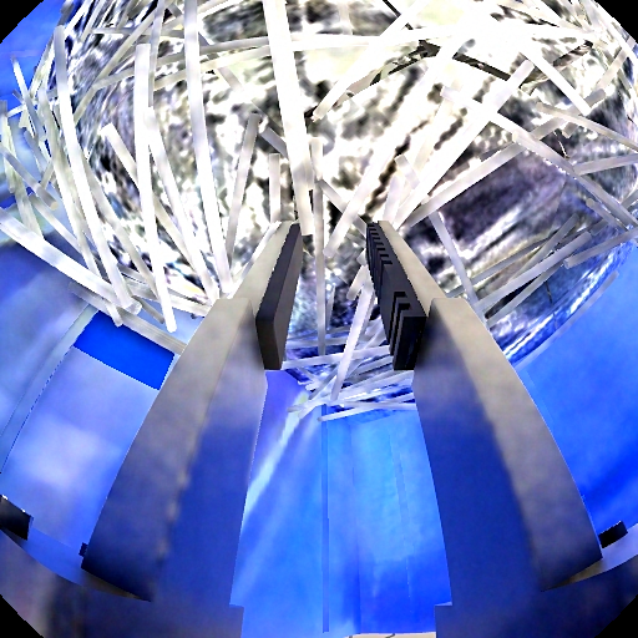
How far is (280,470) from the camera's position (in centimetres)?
15.7

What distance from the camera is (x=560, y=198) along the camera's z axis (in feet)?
0.321

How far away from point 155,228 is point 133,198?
4.2cm

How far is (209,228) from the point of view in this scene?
0.085 m

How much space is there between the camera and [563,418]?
11.7cm

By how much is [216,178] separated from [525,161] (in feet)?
0.440

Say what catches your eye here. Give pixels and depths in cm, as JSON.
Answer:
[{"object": "white tube", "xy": [319, 218], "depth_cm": 10.7}]

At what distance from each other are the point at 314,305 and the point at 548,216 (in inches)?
5.28

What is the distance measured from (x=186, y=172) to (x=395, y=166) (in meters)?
0.086

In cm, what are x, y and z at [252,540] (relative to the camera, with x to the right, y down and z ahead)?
(-3.4, 11.2, 11.4)

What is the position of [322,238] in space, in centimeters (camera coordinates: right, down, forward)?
(0.1, -3.2, 11.3)

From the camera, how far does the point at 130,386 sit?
11.6 cm

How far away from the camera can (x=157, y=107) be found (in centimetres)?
8.7

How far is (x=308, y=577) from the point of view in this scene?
0.119m

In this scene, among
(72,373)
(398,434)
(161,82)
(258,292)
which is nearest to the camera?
(258,292)

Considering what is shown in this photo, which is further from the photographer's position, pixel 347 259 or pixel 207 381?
pixel 347 259

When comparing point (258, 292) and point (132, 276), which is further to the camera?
point (132, 276)

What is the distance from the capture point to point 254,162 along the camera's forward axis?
10.1 centimetres
